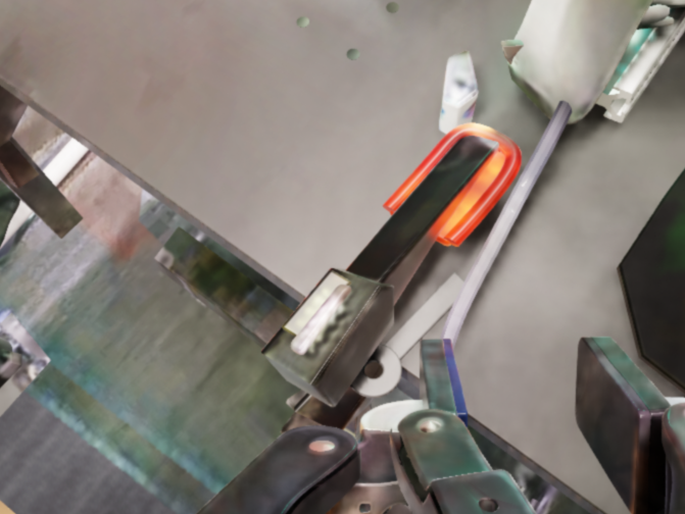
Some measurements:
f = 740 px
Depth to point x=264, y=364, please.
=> The depth is 1102 mm.
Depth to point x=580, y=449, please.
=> The depth is 231 mm.
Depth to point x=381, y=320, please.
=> The depth is 215 mm.
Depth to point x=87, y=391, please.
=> The depth is 1101 mm.
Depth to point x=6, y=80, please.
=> The depth is 289 mm.
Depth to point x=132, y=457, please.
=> The depth is 1064 mm.
